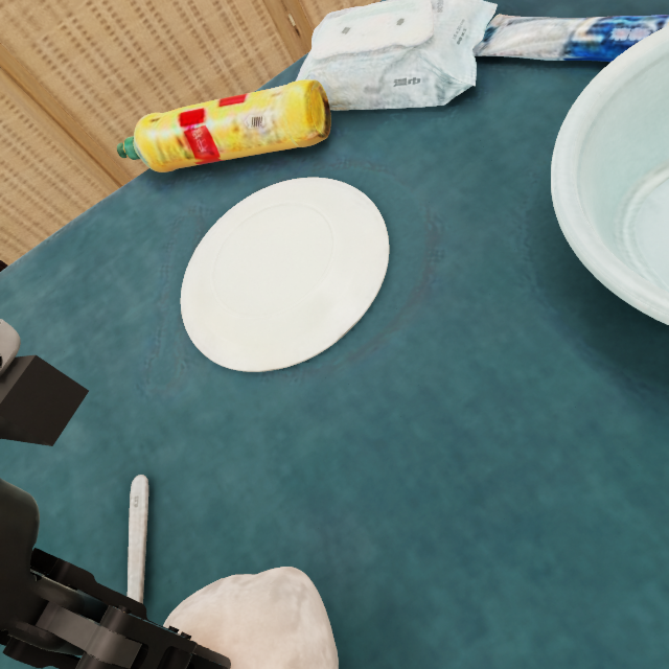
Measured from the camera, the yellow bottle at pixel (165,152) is 638 millimeters away.
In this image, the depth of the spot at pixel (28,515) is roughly 244 millimeters.
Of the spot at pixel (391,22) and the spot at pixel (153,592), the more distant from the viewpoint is the spot at pixel (391,22).
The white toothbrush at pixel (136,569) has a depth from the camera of 462 millimeters.
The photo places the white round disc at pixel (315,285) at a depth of 512 millimeters.
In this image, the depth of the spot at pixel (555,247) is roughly 469 millimeters.
